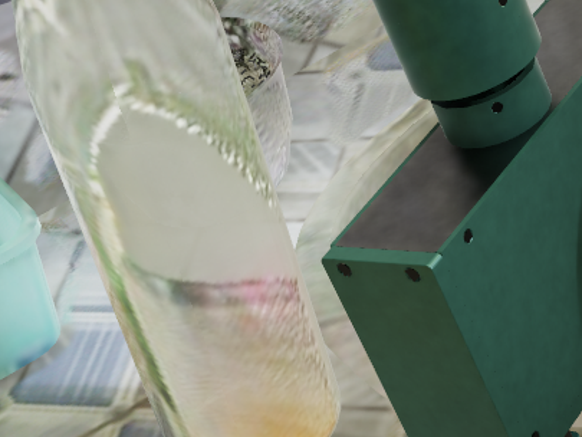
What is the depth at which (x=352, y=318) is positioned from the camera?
24.33 inches

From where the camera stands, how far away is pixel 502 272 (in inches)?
23.79

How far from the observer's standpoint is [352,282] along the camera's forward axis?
0.61 metres

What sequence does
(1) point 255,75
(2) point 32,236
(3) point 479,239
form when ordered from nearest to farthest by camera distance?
1. (3) point 479,239
2. (2) point 32,236
3. (1) point 255,75

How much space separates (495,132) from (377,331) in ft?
0.23

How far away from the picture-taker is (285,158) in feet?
3.24

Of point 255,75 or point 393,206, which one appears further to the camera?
point 255,75

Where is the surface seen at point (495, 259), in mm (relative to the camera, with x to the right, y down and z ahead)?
(61, 12, 601)

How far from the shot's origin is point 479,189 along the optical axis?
1.978 feet

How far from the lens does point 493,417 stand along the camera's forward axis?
1.996ft

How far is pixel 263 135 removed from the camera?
0.96m

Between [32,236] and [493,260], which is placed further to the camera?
[32,236]

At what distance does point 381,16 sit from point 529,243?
0.08m

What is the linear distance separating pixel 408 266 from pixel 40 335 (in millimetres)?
382

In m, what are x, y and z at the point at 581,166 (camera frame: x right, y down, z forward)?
(0.092, -0.017, 0.633)

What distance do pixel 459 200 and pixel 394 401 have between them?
7.3 cm

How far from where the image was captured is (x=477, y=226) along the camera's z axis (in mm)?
594
